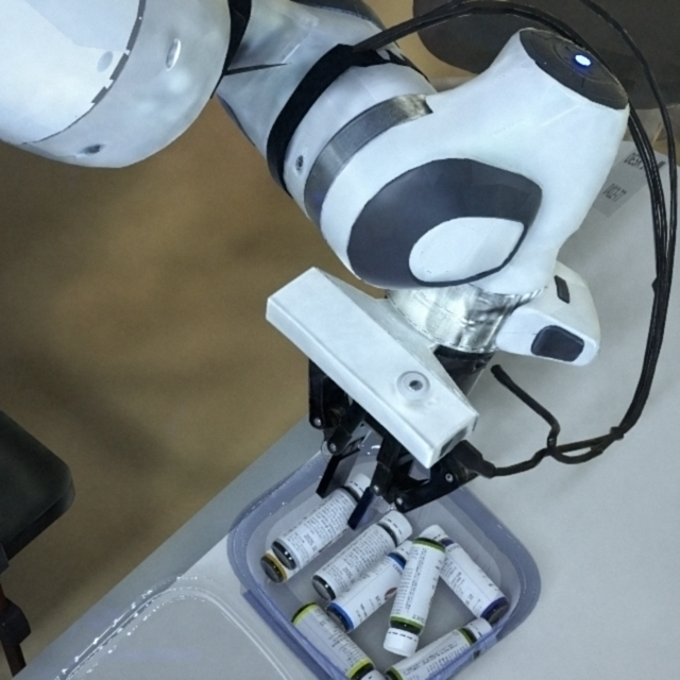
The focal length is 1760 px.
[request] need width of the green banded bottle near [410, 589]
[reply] 0.9 inches
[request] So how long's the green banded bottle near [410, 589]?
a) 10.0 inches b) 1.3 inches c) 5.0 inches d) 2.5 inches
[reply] d) 2.5 inches
